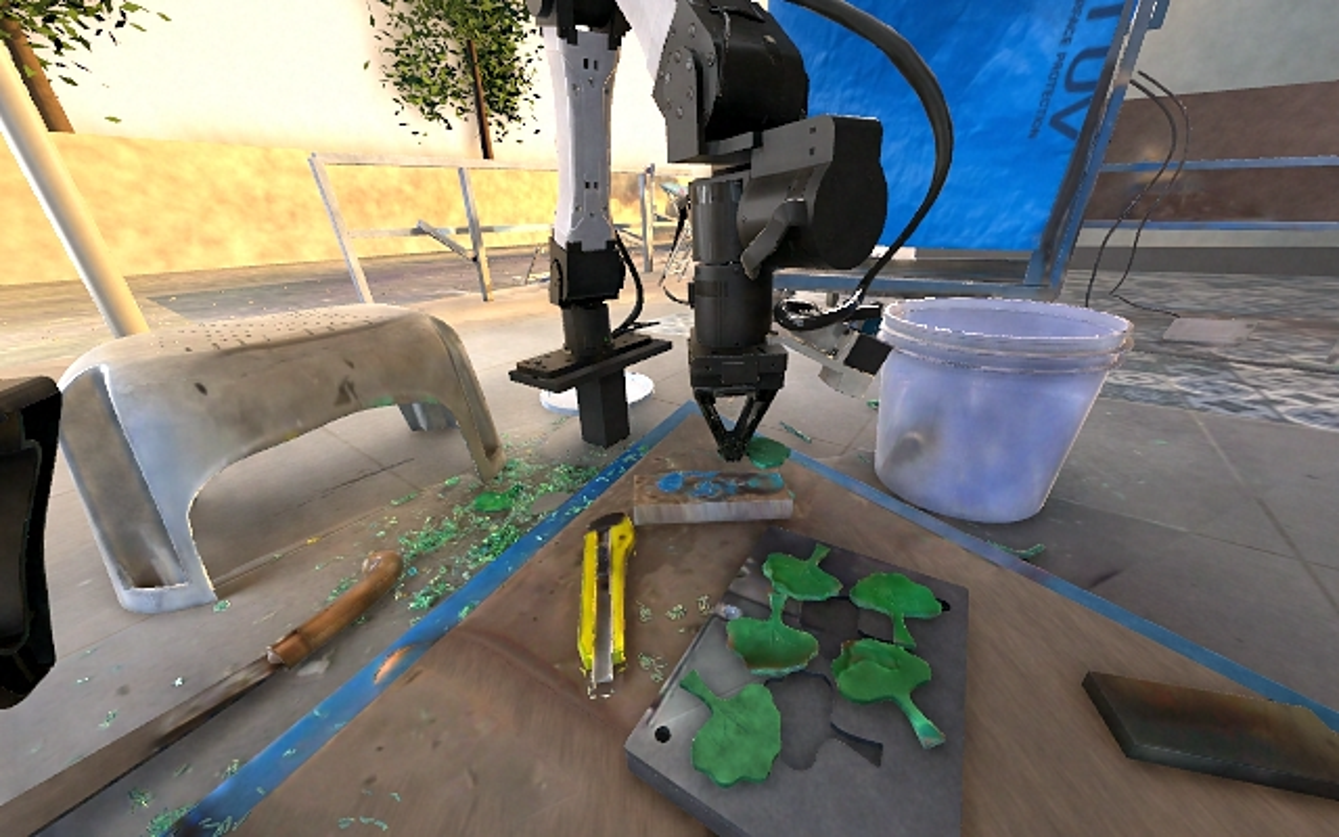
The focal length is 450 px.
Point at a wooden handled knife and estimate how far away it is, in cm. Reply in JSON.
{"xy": [162, 733], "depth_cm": 27.7}
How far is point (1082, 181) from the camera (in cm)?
80.0
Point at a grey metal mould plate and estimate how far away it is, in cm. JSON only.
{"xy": [858, 758], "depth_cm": 21.0}
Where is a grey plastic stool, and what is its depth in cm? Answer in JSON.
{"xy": [187, 413], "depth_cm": 35.8}
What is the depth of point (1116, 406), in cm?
71.6
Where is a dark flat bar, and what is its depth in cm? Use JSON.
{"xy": [1252, 741], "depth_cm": 21.6}
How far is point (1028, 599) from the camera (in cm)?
31.4
